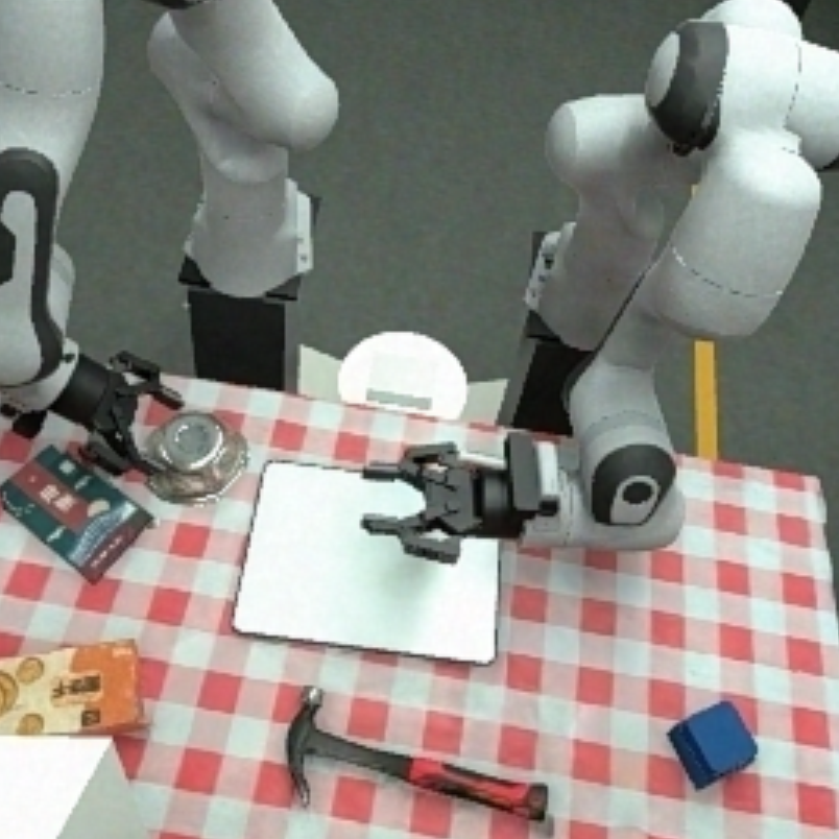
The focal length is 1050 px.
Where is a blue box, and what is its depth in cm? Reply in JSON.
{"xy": [696, 740], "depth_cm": 109.9}
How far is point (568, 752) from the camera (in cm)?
113.2
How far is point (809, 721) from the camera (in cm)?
118.1
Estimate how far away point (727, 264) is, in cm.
90.1
